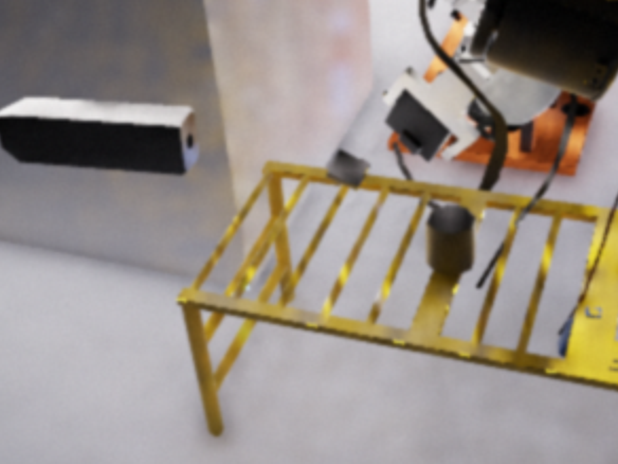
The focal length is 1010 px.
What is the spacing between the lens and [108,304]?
1.900 ft

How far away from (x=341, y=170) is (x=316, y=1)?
23.0cm

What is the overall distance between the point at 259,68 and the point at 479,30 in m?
0.18

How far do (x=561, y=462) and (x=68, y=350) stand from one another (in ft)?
0.87

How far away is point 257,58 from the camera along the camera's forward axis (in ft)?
1.75

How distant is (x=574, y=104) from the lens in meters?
0.46

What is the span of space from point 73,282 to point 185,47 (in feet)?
0.59

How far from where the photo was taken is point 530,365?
0.39m

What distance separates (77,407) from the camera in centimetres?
51.8

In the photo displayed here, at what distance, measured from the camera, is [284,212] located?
1.572 feet

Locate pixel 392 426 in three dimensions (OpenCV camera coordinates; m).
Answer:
(0.041, 0.095, 0.492)

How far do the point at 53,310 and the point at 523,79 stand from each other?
29.2cm

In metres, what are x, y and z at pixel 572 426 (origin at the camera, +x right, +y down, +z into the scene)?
(0.126, 0.093, 0.483)

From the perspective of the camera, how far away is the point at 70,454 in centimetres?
49.4

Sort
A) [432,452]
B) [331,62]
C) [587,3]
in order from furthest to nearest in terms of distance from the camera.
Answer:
[331,62] → [432,452] → [587,3]

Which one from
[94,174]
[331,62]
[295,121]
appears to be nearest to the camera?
[94,174]

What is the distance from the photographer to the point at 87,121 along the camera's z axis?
1.217 ft

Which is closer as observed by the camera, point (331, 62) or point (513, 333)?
point (513, 333)

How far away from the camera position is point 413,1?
847 millimetres

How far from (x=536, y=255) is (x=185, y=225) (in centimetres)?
20.1

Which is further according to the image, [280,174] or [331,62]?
[331,62]

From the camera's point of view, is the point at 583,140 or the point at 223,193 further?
the point at 583,140

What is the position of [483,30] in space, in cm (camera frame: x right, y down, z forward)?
(6.6, -7.6, 38.5)
